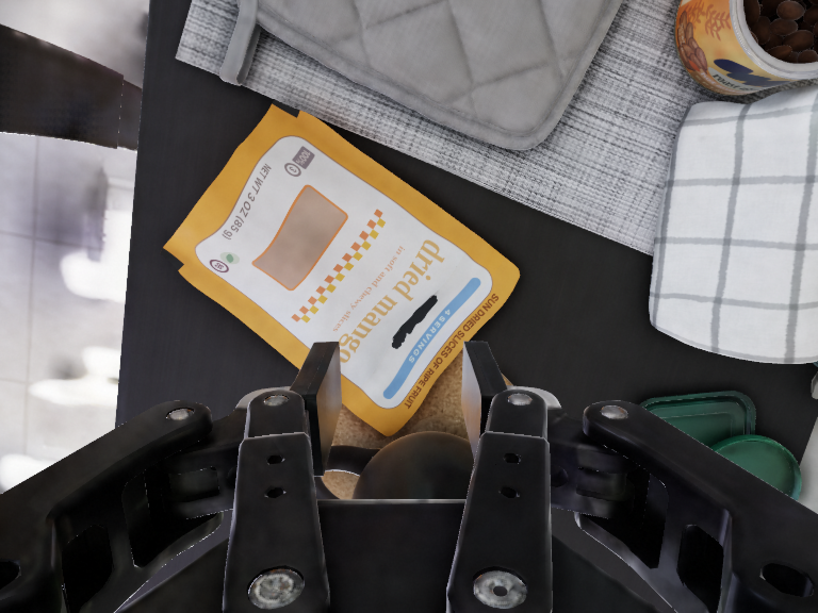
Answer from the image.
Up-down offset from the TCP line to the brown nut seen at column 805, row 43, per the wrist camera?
11.8 centimetres up
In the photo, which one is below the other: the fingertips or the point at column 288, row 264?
the fingertips
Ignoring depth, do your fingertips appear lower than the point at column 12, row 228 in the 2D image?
yes
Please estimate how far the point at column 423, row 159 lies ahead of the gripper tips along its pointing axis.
21.5 centimetres
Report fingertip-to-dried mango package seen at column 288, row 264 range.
18.0 centimetres
